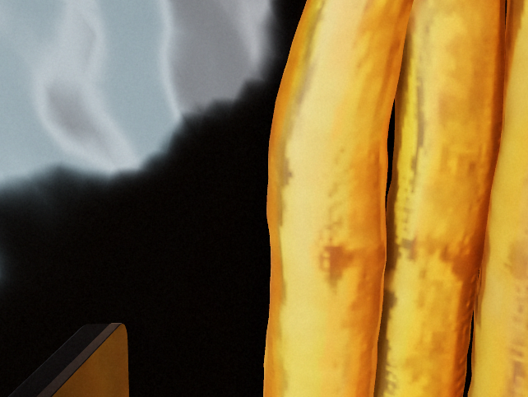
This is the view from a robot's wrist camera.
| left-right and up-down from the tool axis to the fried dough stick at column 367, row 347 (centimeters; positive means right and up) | (+1.4, -2.4) |
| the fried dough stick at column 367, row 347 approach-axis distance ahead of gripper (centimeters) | 8.0 |
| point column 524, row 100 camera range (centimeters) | 17.7 |
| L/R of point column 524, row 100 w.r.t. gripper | right |
